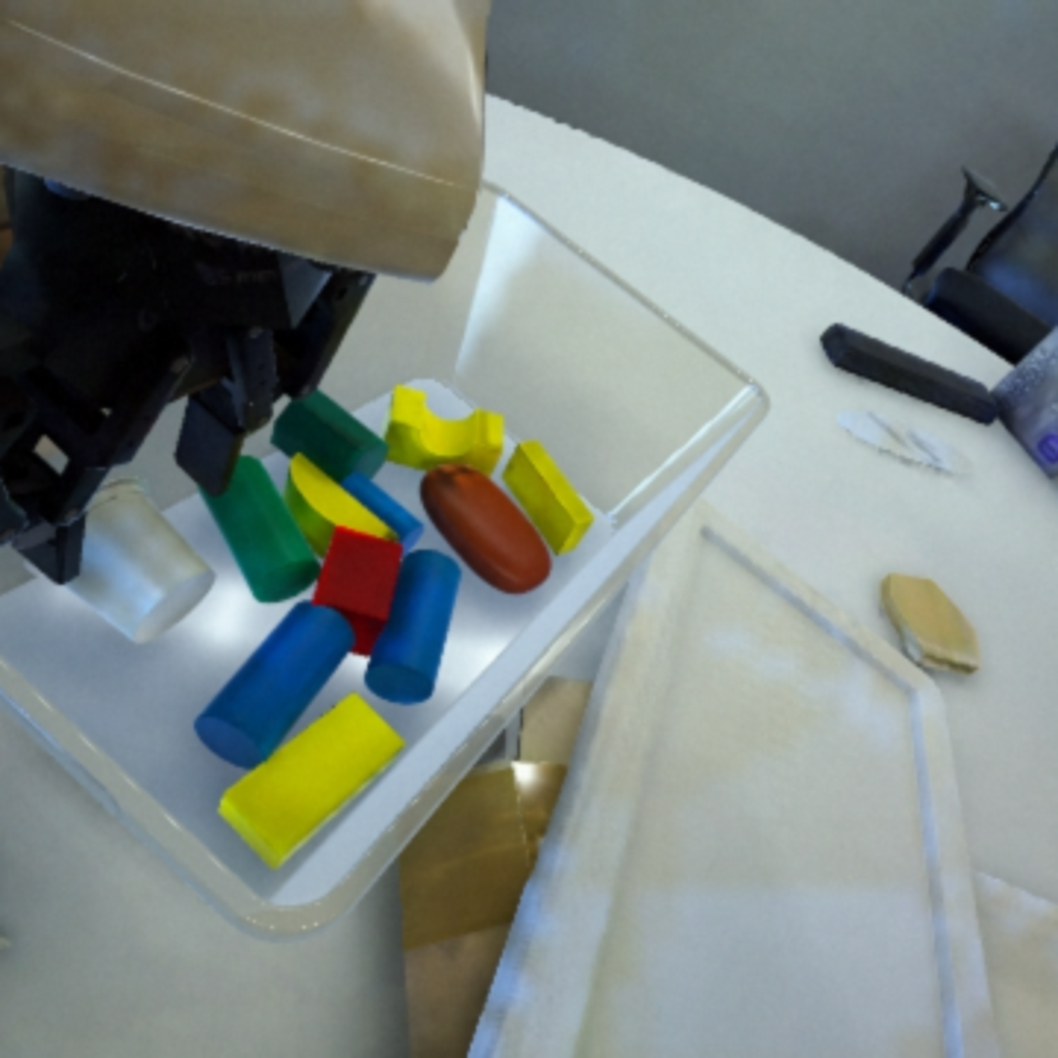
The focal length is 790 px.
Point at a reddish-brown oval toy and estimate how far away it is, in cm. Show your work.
Pixel: (504, 530)
Endpoints: (433, 467), (536, 587)
Size in the image = √((536 − 433)² + (587 − 467)²) = 158 px
Actual size ≈ 8.0 cm
Distance from the camera = focal length × actual size ÷ size in the image = 790 × 8.0 ÷ 158 = 40.0 cm
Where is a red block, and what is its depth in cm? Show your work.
Pixel: (371, 562)
Endpoints: (317, 581), (390, 602)
Size in the image = √((390 − 317)² + (602 − 581)²) = 76 px
Actual size ≈ 3.0 cm
Distance from the camera = focal length × actual size ÷ size in the image = 790 × 3.0 ÷ 76 = 31.2 cm
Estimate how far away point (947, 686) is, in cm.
50.0
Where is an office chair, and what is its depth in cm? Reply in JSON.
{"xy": [1003, 318], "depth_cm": 180.4}
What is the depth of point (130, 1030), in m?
0.232
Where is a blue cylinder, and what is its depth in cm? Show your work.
Pixel: (263, 697)
Endpoints: (247, 658), (305, 708)
Size in the image = √((305 − 247)² + (708 − 658)²) = 77 px
Actual size ≈ 2.8 cm
Distance from the camera = focal length × actual size ÷ size in the image = 790 × 2.8 ÷ 77 = 28.7 cm
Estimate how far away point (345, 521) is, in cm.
34.7
